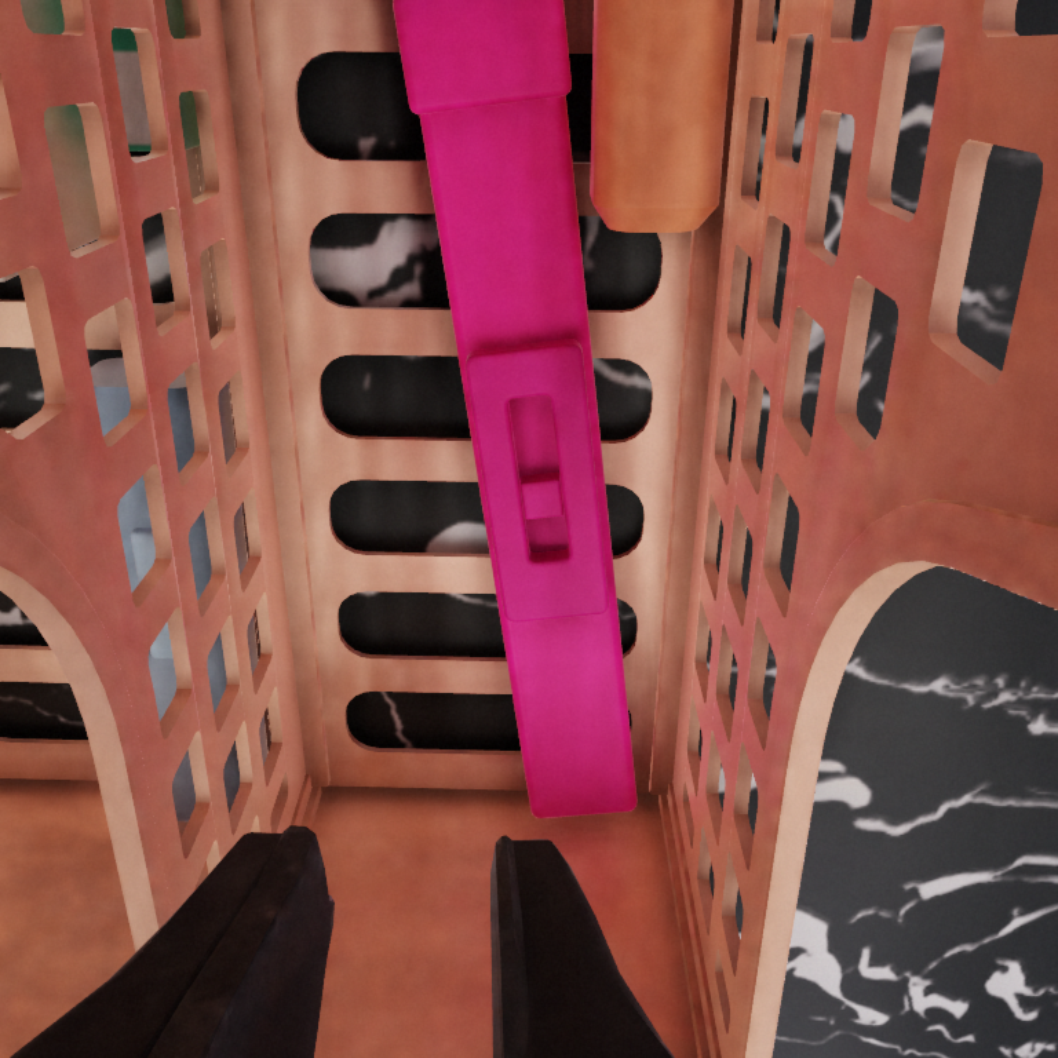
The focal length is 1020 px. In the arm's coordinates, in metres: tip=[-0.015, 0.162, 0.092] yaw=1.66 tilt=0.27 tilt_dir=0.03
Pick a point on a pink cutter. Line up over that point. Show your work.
Pink cutter: at (493, 160)
Where the gripper would land: (480, 511)
Offset right in the image ≈ 0.004 m
Offset up in the image ≈ 0.067 m
Image right, in the arm's axes = (cos(yaw), sin(yaw)) = (cos(1.66), sin(1.66)) = (-0.089, 0.996)
Image up, in the arm's axes = (-sin(yaw), cos(yaw)) = (-0.996, -0.089)
Move = offset right × image right + offset up × image up = 0.004 × (-0.089, 0.996) + 0.067 × (-0.996, -0.089) = (-0.067, -0.002) m
Target = tip + move = (-0.015, 0.162) + (-0.067, -0.002) = (-0.082, 0.160) m
Distance to move = √((-0.067)² + (-0.002)²) = 0.067 m
Lined up before moving (within 0.02 m)? 0.067 ≥ 0.02, so no
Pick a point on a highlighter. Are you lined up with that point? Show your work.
Highlighter: at (652, 58)
Where the gripper would land: (480, 511)
Offset right in the image ≈ 0.026 m
Offset up in the image ≈ 0.081 m
Image right, in the arm's axes = (cos(yaw), sin(yaw)) = (cos(1.66), sin(1.66)) = (-0.089, 0.996)
Image up, in the arm's axes = (-sin(yaw), cos(yaw)) = (-0.996, -0.089)
Move = offset right × image right + offset up × image up = 0.026 × (-0.089, 0.996) + 0.081 × (-0.996, -0.089) = (-0.083, 0.019) m
Target = tip + move = (-0.015, 0.162) + (-0.083, 0.019) = (-0.098, 0.181) m
Distance to move = √((-0.083)² + 0.019²) = 0.085 m
Lined up (within 0.02 m)? 0.085 ≥ 0.02, so no
